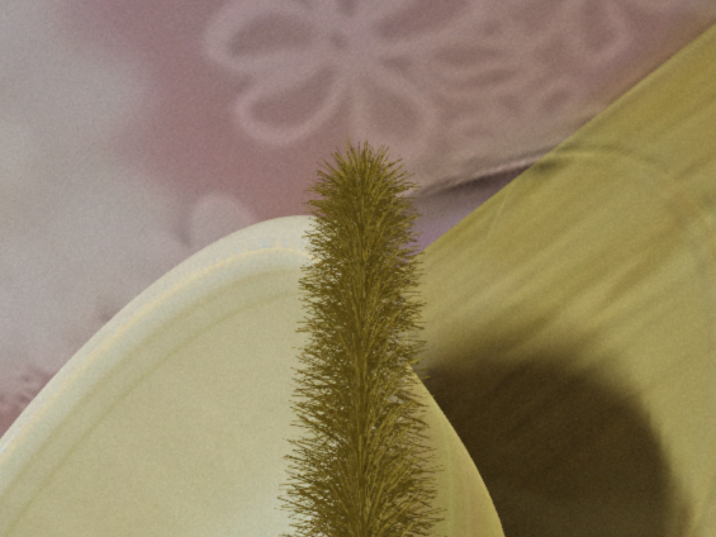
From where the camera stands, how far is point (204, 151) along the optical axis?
437 mm

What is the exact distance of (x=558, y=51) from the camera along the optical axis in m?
0.408

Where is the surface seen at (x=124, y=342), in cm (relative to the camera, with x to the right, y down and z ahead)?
(-7.1, 2.3, 37.8)

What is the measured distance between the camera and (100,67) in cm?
42.9

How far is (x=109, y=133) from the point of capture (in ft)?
1.445

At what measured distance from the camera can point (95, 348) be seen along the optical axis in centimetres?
38.1

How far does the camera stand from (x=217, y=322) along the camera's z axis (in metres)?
0.364

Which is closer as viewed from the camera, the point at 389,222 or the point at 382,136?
the point at 389,222

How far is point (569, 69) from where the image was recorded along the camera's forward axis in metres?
0.412

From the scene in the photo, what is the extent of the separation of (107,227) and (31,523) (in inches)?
4.68

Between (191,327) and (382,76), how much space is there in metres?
0.109

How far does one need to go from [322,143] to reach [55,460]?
0.455ft

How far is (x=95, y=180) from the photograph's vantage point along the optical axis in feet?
1.477

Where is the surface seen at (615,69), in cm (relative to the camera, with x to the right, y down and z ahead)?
(8.5, -6.6, 41.2)

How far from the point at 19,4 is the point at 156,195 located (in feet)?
0.262

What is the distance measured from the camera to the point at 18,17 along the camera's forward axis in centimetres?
42.3

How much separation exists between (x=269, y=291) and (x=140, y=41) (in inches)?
4.89

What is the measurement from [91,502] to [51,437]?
0.97 inches

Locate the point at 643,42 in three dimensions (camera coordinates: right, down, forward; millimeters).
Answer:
(92, -73, 405)
